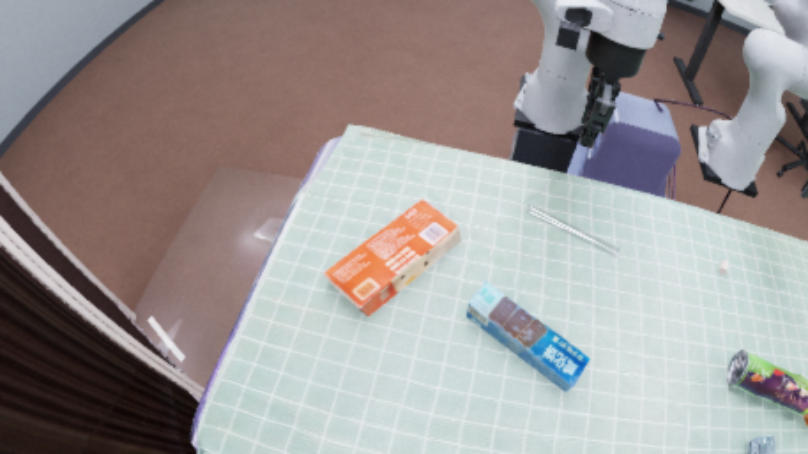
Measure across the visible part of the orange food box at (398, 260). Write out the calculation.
Real size ≈ 9.6 cm
Edge pixels: (377, 233), (413, 278)
Size in the image = √((413 - 377)² + (278 - 233)²) = 58 px
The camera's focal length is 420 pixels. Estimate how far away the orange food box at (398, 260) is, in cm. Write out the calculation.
Depth = focal length · real size / size in the image = 420 · 9.6 / 58 = 69.5 cm
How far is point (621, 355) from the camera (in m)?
0.609
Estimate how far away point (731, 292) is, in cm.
66.5
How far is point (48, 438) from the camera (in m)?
0.291
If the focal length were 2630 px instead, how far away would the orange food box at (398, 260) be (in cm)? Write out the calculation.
Depth = focal length · real size / size in the image = 2630 · 9.6 / 58 = 435.3 cm
